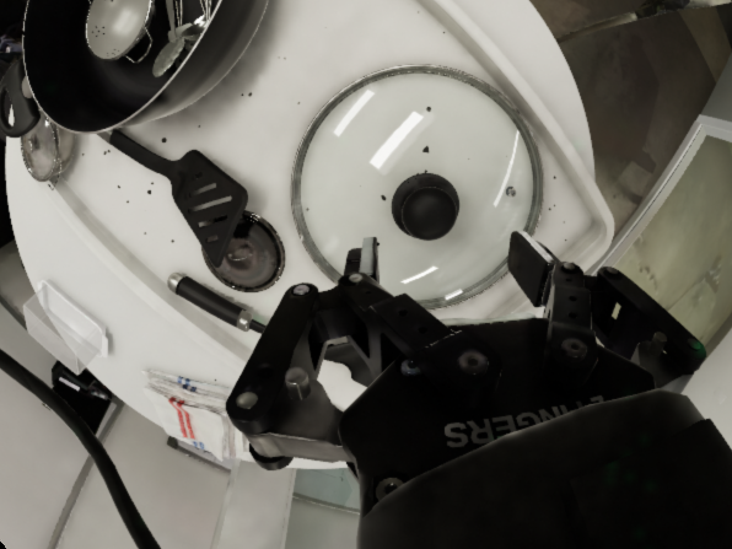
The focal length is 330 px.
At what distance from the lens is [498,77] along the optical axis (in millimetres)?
235

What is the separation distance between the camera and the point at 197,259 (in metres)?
0.34

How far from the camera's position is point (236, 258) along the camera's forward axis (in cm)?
33.4

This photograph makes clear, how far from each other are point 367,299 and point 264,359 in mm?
38

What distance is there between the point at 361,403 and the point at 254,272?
0.30 meters

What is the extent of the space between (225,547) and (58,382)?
2.431 ft

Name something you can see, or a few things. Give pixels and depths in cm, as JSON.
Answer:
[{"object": "black serving spoon", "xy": [230, 312], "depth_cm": 34.7}, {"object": "steel colander", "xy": [130, 25], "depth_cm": 20.5}, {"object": "clear butter dish cover", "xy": [71, 332], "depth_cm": 35.9}, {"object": "folded towel", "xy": [214, 431], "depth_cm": 44.1}, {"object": "black spatula", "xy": [227, 187], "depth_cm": 26.7}]

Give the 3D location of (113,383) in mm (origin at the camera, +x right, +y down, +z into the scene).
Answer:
(-502, 228, 494)

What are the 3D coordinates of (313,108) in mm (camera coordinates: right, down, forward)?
(-48, -147, 264)

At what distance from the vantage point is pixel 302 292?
107 mm

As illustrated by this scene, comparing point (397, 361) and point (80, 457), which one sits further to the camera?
point (80, 457)

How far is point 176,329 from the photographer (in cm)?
40.5

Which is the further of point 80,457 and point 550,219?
point 80,457

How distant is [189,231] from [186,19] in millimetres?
228

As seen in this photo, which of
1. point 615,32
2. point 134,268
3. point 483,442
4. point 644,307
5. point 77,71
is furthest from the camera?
point 615,32

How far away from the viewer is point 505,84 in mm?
234

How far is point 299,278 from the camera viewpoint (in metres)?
0.35

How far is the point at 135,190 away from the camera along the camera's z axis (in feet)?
0.99
